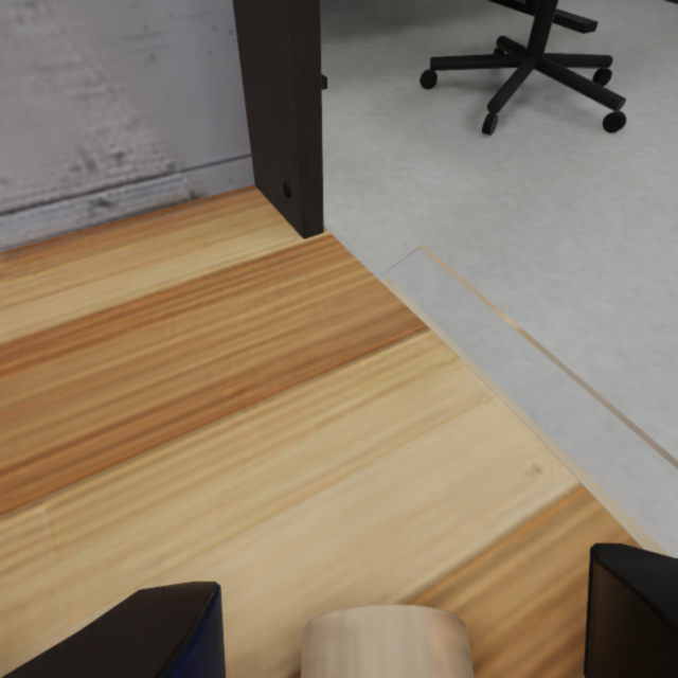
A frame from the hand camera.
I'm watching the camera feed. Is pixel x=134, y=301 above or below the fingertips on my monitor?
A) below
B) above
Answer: B)
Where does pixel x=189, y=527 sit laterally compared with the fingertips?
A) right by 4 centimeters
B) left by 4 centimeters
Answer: B)
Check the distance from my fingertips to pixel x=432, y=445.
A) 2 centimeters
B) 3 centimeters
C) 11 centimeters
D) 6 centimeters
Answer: D)
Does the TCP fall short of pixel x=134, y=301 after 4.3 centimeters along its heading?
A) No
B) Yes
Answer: B)
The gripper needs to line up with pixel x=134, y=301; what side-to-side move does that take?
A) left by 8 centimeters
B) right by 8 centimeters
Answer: A)
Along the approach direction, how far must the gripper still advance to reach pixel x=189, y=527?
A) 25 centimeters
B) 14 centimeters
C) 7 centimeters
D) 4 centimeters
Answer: D)
